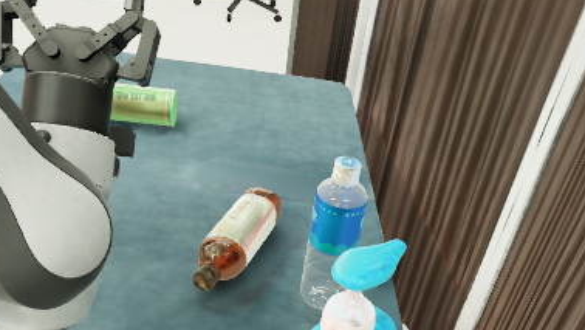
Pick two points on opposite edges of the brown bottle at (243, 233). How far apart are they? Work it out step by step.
Physical size ≈ 6.3 cm
Endpoints: (223, 217), (259, 245)
Size in the image = √((259 − 223)² + (245 − 217)²) = 46 px
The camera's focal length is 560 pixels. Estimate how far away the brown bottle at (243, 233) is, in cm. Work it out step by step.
Distance from the camera = focal length × physical size ÷ size in the image = 560 × 6.3 ÷ 46 = 76.7 cm
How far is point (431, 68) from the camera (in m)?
1.273
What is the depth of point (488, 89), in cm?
115.9
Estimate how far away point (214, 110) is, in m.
1.136
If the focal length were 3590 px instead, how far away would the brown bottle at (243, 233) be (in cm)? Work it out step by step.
Distance from the camera = focal length × physical size ÷ size in the image = 3590 × 6.3 ÷ 46 = 491.7 cm
